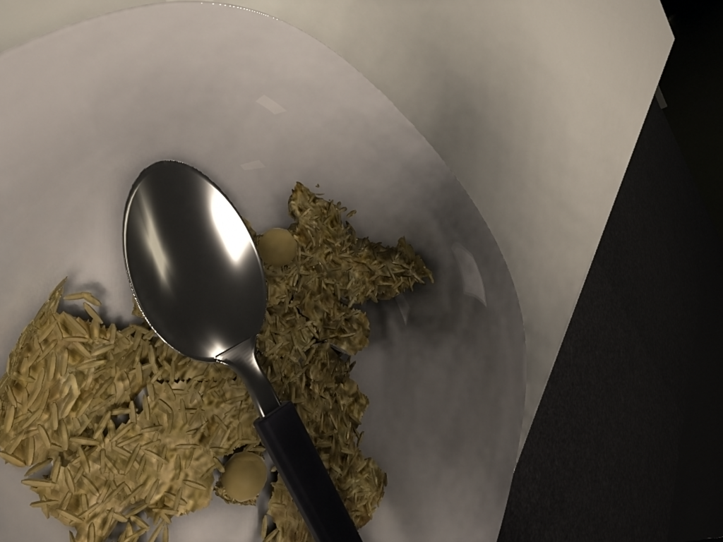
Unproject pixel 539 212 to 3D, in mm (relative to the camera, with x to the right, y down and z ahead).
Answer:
(128, -42, 305)

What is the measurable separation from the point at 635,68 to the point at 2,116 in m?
0.60

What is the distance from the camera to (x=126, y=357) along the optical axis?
0.409 feet

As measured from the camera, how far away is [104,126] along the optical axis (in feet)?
0.37

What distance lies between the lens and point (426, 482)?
0.17 m

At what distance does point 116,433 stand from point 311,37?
0.458 feet

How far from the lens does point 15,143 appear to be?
95 mm

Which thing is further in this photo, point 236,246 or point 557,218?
point 557,218

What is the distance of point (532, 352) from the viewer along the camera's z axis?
0.27 meters

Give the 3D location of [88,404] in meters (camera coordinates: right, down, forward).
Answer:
(-0.075, 0.037, 0.116)

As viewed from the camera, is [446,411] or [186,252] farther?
[446,411]

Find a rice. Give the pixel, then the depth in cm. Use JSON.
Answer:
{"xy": [306, 296], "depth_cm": 16.4}

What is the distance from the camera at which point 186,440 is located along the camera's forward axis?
0.432 feet

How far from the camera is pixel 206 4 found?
0.407ft

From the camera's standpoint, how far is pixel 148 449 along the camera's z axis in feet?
0.40

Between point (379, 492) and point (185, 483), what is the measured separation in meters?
0.08

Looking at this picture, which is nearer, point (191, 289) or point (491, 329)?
point (191, 289)

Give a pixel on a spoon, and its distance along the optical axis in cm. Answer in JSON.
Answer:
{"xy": [201, 258], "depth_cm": 13.3}

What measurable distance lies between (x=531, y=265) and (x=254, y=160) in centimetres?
20.6
